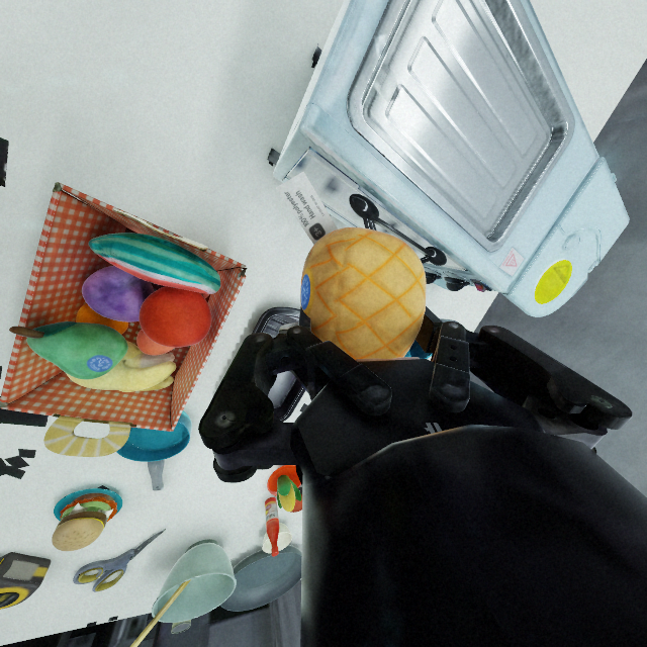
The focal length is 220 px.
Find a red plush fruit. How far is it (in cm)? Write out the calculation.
Pixel: (185, 311)
Edges: (170, 346), (180, 289)
Apparent size = sqrt((180 - 170)**2 + (346 - 289)**2) = 58 px
True size ~ 7.1 cm
Distance = focal length * true size / apparent size = 220 * 7.1 / 58 = 26.9 cm
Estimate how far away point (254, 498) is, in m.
0.580
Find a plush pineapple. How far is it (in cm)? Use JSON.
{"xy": [372, 293], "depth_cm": 11.6}
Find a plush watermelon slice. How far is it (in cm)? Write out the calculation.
Pixel: (155, 261)
Edges: (148, 282), (163, 238)
Apparent size = sqrt((163 - 148)**2 + (282 - 238)**2) = 46 px
True size ~ 5.2 cm
Distance = focal length * true size / apparent size = 220 * 5.2 / 46 = 24.9 cm
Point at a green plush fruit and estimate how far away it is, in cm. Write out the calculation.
Pixel: (87, 342)
Edges: (66, 372), (69, 321)
Apparent size = sqrt((69 - 66)**2 + (372 - 321)**2) = 51 px
True size ~ 5.7 cm
Distance = focal length * true size / apparent size = 220 * 5.7 / 51 = 24.6 cm
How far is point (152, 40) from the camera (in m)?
0.256
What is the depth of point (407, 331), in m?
0.131
